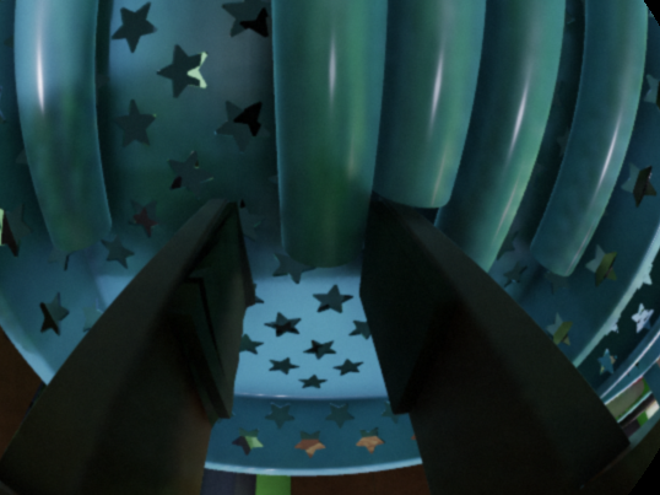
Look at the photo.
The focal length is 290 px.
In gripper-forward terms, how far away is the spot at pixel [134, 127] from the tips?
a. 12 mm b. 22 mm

b

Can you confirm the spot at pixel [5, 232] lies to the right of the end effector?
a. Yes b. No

b

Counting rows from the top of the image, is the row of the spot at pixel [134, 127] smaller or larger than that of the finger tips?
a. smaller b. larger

a

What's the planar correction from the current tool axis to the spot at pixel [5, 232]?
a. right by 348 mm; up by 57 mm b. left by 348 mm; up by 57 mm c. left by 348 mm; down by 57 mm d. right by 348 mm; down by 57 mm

c

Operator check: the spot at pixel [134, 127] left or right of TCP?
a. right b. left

b

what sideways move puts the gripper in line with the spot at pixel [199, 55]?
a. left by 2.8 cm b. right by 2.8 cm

a

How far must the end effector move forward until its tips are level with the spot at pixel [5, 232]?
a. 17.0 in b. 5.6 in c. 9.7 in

b

